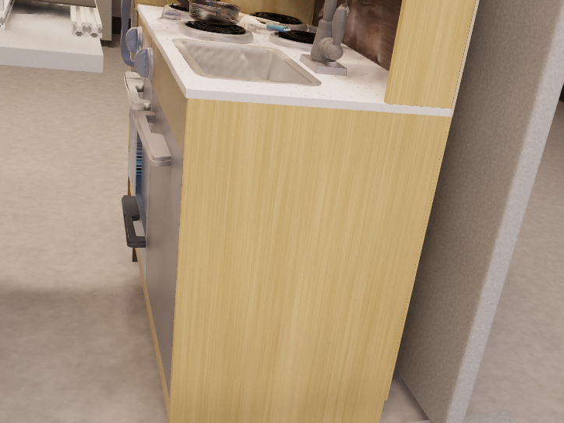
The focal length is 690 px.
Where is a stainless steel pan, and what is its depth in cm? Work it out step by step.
Position in the image: (228, 17)
Endpoints: (189, 8), (238, 15)
Apparent size = √((238 − 189)² + (15 − 8)²) = 49 px
Physical size ≈ 8.8 cm
Depth = focal length × physical size ÷ apparent size = 690 × 8.8 ÷ 49 = 123.9 cm
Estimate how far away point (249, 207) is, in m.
0.97
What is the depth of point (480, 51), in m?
1.08
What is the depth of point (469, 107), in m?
1.12
